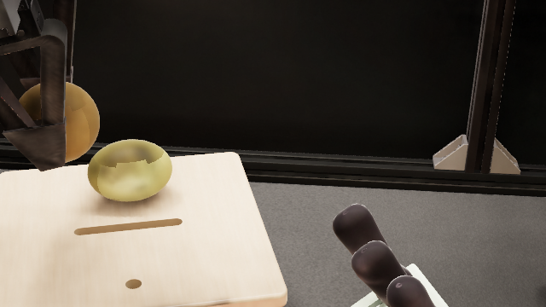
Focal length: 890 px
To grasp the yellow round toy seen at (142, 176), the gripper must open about 47 mm.
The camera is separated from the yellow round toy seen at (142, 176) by 501 mm.
